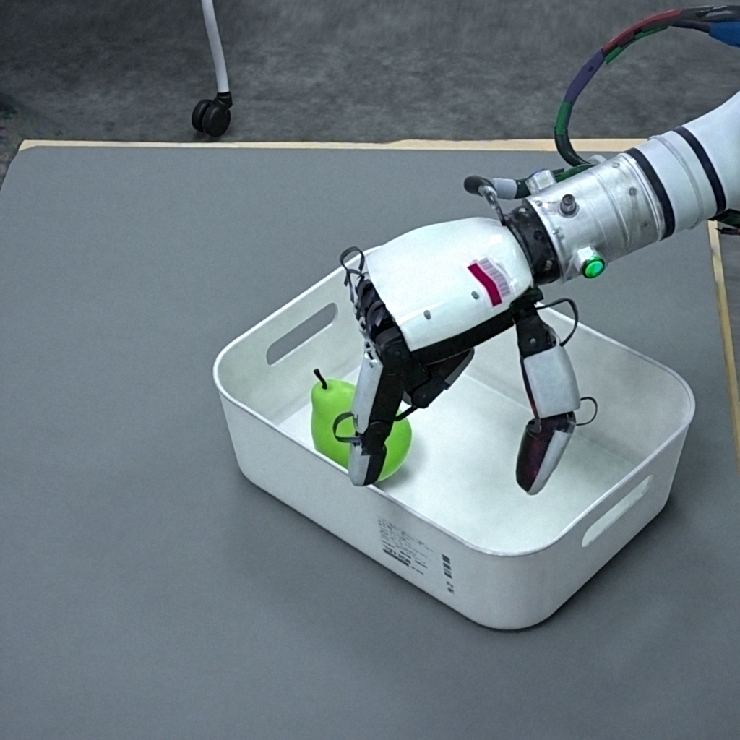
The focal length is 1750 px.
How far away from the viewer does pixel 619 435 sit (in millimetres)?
1261

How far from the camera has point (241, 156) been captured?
1.564 meters

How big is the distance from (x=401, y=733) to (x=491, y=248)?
310 mm

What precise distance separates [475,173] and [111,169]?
32.2cm

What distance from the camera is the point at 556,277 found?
1.042 meters

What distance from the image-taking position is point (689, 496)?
4.059 feet

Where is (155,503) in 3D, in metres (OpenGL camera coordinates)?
(-0.153, -0.095, -1.249)

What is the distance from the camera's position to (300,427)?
1.298 m

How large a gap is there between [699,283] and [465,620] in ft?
1.310

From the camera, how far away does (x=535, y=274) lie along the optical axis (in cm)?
103.4

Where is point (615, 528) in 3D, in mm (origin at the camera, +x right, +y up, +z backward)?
(163, -105, -1162)

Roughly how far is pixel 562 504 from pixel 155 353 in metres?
0.350

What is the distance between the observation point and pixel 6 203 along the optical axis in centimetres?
152.3

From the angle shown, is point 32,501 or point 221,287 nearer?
point 32,501

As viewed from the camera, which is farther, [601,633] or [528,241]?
[601,633]

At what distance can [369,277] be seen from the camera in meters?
1.069

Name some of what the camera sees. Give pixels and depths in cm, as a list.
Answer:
- black caster wheel (204, 121): 291.0 cm

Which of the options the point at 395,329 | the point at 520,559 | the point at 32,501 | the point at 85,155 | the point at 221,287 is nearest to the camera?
the point at 395,329
